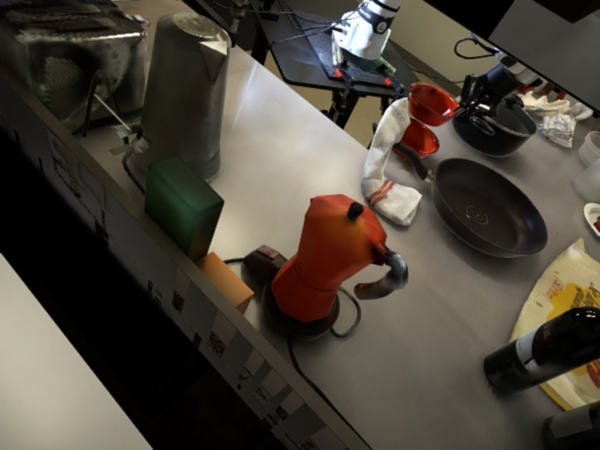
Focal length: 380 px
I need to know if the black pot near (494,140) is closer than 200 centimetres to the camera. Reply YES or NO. YES
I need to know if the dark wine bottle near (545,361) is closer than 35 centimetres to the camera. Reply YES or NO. NO
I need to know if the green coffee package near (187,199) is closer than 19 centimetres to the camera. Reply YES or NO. NO
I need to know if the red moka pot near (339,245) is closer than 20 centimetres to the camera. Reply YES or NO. NO
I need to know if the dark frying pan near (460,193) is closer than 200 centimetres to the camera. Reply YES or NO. YES
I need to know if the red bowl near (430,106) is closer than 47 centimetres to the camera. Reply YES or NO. NO
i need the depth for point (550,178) Approximately 127.5 centimetres.
